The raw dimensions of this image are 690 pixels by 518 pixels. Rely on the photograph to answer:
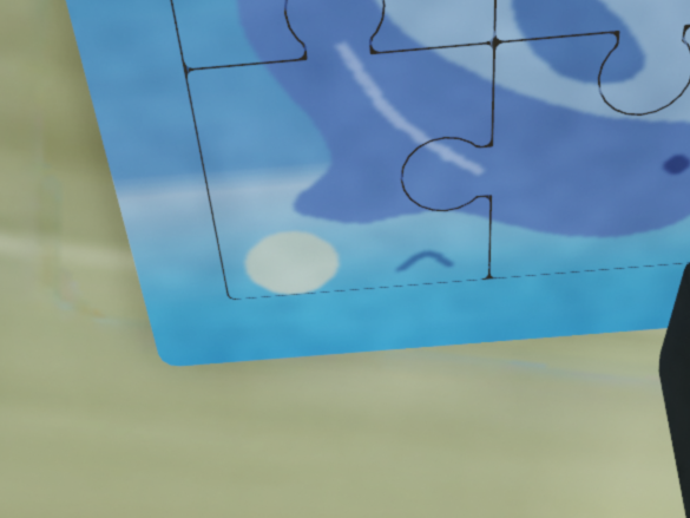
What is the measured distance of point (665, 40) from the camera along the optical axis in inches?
5.07

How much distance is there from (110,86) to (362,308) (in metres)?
0.052

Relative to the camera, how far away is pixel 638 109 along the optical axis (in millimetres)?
135

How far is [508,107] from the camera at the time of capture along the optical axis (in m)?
0.134

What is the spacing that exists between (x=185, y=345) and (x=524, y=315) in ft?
0.178

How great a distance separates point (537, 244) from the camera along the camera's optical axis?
149 millimetres

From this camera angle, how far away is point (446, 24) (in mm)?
126

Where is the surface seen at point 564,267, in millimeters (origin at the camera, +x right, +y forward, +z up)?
(33, 152, -1)

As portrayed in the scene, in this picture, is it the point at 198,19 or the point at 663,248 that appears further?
the point at 663,248

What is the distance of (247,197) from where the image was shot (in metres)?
0.141

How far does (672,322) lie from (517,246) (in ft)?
0.173

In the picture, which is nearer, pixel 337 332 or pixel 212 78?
pixel 212 78

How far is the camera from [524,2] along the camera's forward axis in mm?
125

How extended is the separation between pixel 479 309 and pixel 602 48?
0.152 ft

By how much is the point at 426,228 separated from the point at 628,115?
3.2 centimetres

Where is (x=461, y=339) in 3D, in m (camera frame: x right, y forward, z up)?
(0.019, 0.161, -0.013)

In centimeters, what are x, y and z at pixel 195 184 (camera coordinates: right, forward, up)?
(-2.1, 14.0, 1.0)

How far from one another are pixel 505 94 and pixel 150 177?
5.0 cm

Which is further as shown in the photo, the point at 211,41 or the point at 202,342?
the point at 202,342

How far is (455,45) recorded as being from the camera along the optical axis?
128mm

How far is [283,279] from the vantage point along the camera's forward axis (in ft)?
0.496
